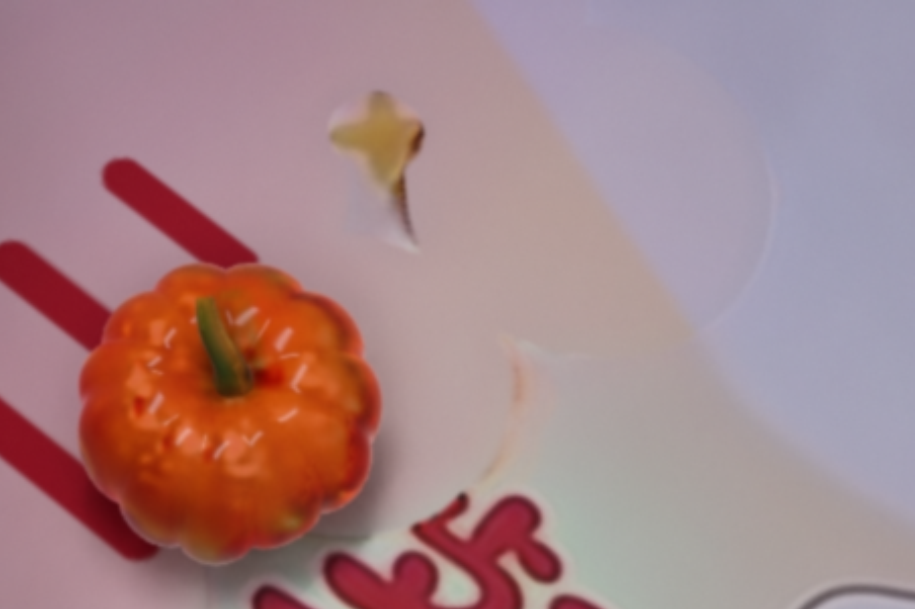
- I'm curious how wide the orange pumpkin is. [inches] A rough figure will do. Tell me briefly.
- Roughly 3 inches.
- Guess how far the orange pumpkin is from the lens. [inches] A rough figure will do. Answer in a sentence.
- It's about 27 inches away.
